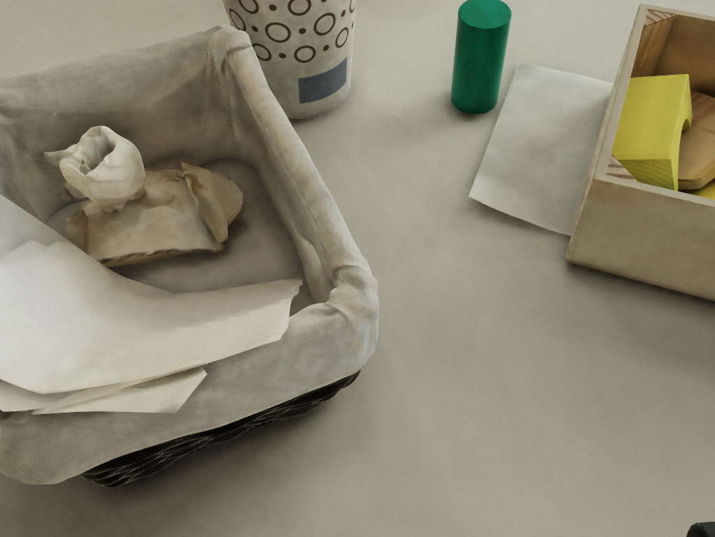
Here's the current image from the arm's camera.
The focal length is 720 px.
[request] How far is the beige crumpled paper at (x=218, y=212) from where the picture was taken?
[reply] 34.9 cm
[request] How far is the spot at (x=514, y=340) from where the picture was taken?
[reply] 34.1 cm
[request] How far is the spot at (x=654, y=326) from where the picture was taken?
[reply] 34.3 cm
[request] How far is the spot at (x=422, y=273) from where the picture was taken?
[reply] 36.5 cm
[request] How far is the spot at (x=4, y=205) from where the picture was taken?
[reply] 29.5 cm
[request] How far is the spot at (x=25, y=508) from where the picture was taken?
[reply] 30.2 cm
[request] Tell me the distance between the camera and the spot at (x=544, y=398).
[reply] 32.3 cm
